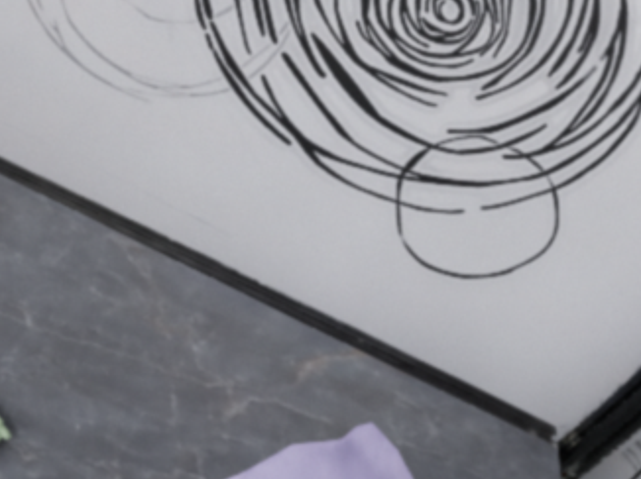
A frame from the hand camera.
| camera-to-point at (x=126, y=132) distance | 50.1 cm |
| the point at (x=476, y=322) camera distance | 54.6 cm |
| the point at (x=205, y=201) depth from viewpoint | 52.3 cm |
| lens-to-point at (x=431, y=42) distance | 43.2 cm |
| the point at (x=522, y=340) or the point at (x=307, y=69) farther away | The point at (x=522, y=340) |
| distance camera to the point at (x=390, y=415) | 47.0 cm |
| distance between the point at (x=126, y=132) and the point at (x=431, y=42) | 23.3 cm |
